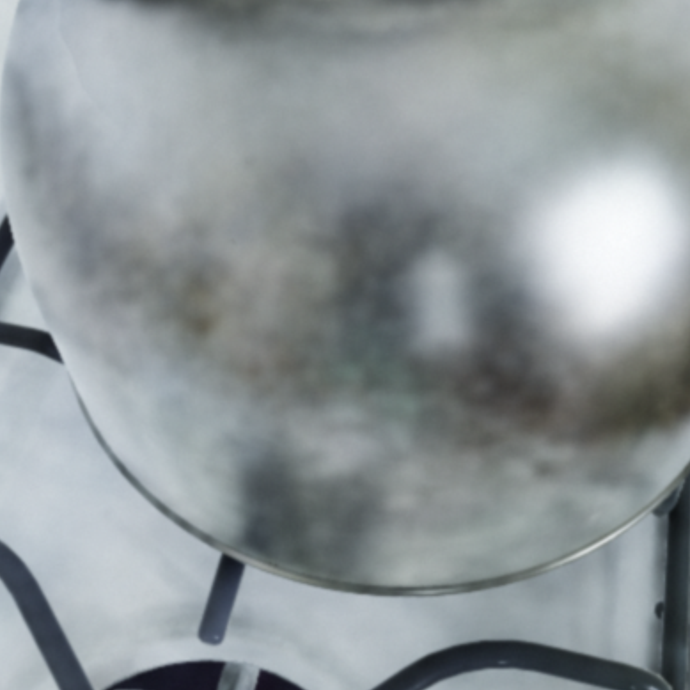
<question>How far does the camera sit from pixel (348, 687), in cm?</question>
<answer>27.6 cm</answer>
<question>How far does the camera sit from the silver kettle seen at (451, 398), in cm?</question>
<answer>17.0 cm</answer>
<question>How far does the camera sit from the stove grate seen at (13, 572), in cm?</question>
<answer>24.4 cm</answer>
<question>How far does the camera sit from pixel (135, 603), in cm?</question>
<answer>29.3 cm</answer>
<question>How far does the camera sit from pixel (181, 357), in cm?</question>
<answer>17.9 cm</answer>
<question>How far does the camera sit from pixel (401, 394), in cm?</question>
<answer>17.0 cm</answer>
